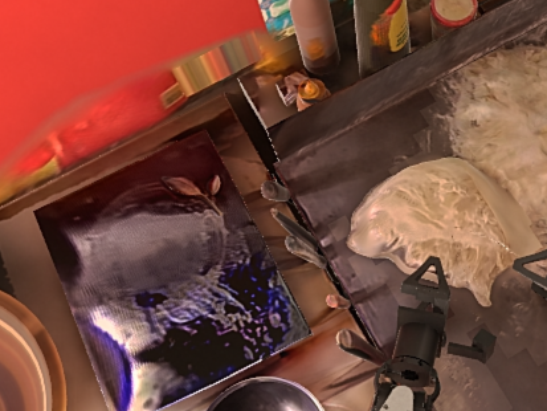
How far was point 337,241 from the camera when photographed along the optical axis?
1.442m

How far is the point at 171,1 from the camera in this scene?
4.306 feet

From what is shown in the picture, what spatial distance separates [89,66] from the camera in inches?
53.37

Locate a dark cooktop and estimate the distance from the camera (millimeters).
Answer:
(172, 260), 1427 millimeters

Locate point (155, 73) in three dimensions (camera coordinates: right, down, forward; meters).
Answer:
(-0.174, -0.200, 1.440)

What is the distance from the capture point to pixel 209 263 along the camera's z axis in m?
1.416

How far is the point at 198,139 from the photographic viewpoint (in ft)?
4.895

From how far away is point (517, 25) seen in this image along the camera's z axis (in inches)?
58.31

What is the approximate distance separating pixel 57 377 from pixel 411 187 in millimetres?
558

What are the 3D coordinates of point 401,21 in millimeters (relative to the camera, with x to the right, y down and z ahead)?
(184, -264, 1311)

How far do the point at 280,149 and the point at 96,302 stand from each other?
0.354 metres

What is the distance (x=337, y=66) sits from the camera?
4.998 feet

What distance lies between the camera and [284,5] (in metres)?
1.439

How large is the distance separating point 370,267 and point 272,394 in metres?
0.241

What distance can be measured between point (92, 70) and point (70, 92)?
0.048 metres
